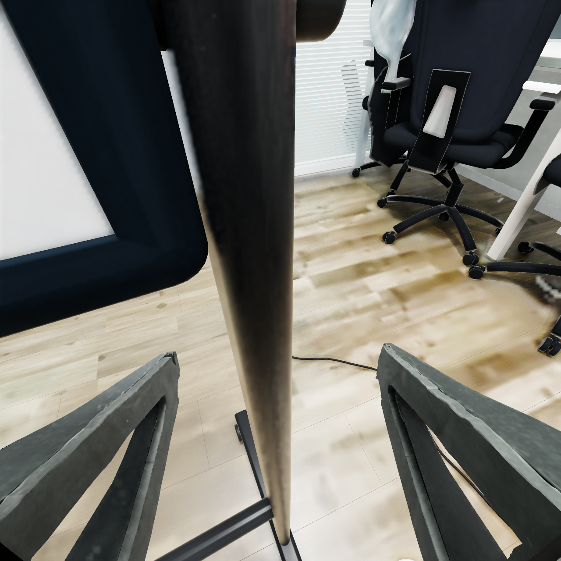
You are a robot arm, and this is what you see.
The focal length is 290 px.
Estimate depth: the chair at [489, 48]. Give it in inches. No need to be exact. Return JSON.
=> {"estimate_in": 36}
Tell me: pixel [133, 422] or pixel [211, 357], which is nearer the camera? Return JSON.
=> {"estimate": "pixel [133, 422]"}
Which of these is closer to the viewer: pixel [389, 302] or pixel [229, 181]? Return JSON.
=> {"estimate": "pixel [229, 181]"}
Tell me the distance between pixel [133, 422] and the chair at [489, 48]. Give it in inches. No need to be exact. Return JSON.
=> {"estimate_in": 53}
